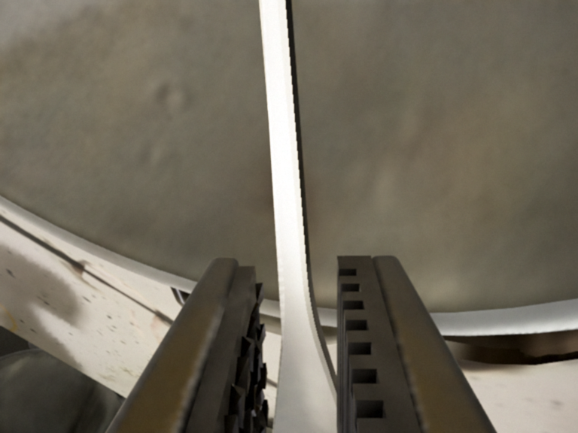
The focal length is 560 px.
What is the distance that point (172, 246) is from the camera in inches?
6.80

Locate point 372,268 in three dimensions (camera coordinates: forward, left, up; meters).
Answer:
(0.063, -0.009, -0.006)

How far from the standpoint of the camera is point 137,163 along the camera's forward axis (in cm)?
19.0

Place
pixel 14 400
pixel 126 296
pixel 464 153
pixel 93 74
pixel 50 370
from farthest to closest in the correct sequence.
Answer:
pixel 50 370 > pixel 14 400 > pixel 126 296 > pixel 93 74 > pixel 464 153

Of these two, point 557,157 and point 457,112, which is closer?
point 557,157

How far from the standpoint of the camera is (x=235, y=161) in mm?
181

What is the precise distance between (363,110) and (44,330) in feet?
1.173

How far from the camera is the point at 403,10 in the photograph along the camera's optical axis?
6.26 inches

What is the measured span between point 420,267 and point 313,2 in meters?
0.097

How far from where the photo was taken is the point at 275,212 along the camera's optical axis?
5.7cm

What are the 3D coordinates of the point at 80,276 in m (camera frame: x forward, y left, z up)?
(0.312, 0.116, -0.033)

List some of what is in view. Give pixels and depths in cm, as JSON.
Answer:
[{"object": "metal utensil", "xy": [299, 380], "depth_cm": 7.9}]

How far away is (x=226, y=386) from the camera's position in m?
0.044

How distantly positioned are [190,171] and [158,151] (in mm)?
15

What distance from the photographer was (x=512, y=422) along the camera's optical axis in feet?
0.781

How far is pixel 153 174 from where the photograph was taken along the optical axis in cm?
18.7

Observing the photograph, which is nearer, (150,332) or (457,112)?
(457,112)

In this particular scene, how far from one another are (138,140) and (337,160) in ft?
0.239
